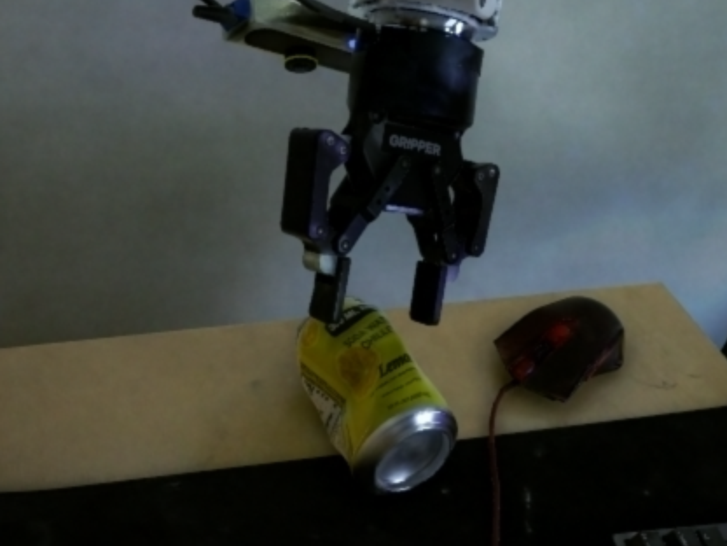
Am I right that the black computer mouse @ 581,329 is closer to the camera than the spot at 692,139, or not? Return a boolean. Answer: True
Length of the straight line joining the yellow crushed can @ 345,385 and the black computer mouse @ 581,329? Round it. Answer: Roughly 19 centimetres
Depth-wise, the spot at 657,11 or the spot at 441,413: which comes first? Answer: The spot at 441,413
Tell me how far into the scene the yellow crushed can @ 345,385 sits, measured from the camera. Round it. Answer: Roughly 52 centimetres
